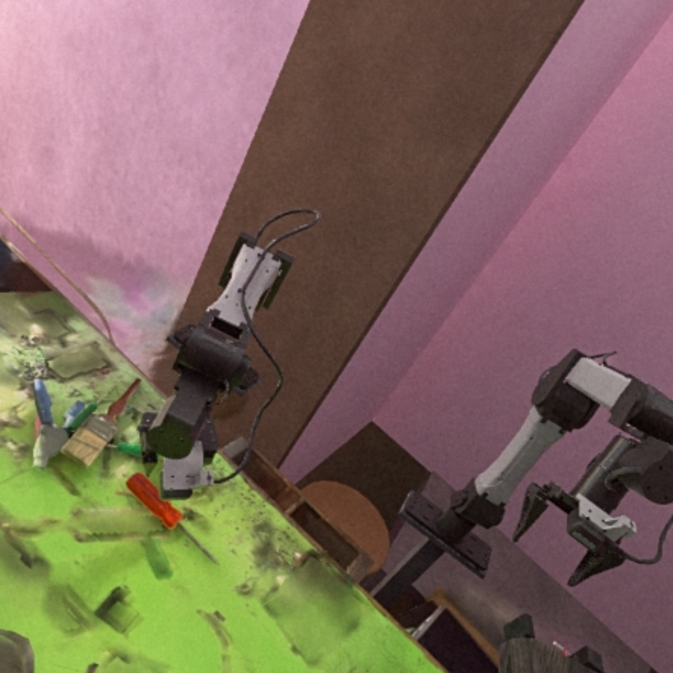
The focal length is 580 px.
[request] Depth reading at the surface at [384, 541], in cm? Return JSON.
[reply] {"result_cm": 160.7}
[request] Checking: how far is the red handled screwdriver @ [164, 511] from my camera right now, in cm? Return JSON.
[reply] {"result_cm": 90.5}
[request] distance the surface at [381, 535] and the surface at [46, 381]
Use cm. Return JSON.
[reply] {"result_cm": 99.6}
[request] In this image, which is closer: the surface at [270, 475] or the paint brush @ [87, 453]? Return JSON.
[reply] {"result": "paint brush @ [87, 453]"}
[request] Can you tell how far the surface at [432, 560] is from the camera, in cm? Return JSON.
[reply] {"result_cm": 121.9}
